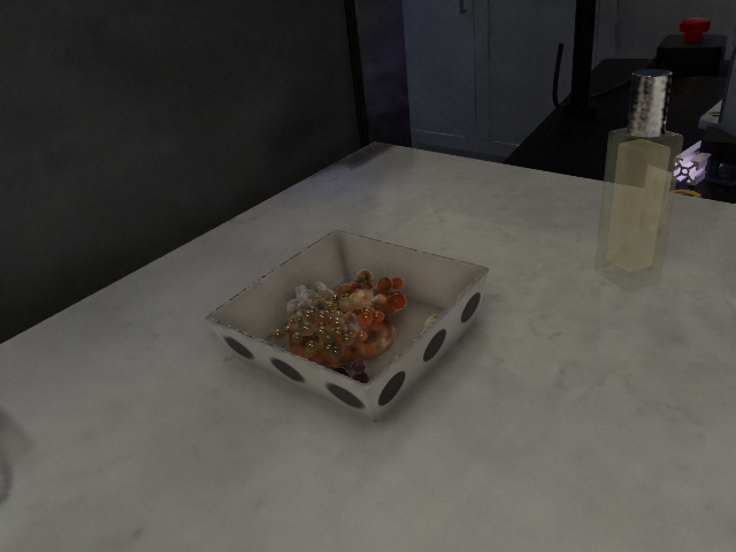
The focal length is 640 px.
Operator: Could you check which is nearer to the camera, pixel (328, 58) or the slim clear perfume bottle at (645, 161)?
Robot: the slim clear perfume bottle at (645, 161)
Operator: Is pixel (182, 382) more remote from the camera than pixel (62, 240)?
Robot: no
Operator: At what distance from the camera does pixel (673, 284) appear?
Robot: ~14.3 inches
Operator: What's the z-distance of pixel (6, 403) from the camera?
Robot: ~13.3 inches
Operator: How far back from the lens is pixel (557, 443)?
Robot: ~10.8 inches
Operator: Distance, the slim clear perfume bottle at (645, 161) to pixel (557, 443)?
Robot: ~5.9 inches
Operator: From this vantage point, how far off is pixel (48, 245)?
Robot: ~16.5 inches
